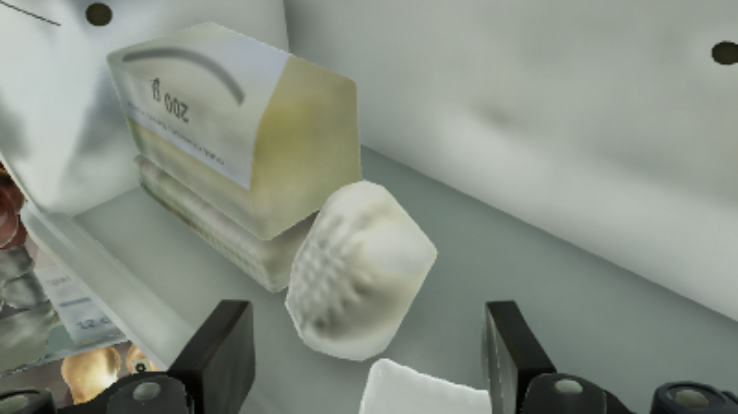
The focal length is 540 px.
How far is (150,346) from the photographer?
0.541 feet

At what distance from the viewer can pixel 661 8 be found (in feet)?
0.444

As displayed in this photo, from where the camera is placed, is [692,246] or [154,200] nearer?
[692,246]

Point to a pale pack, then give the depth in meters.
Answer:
[248, 150], 0.148 meters

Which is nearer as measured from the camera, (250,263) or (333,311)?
(333,311)

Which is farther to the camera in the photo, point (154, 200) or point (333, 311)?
point (154, 200)

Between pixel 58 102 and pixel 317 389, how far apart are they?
135mm

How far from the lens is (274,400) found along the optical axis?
0.149m

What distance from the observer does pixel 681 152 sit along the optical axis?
0.149 metres

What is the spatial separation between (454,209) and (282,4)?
4.75 inches

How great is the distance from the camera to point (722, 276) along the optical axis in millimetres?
158

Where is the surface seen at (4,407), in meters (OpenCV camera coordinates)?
(-0.057, 0.031, 0.088)

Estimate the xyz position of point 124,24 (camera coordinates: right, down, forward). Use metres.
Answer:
(-0.087, -0.066, 0.198)

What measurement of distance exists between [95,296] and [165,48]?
0.087m

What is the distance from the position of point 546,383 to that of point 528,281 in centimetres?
8.8

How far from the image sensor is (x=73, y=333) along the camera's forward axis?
600 mm

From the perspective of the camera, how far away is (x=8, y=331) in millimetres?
618

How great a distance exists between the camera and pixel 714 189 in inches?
5.81
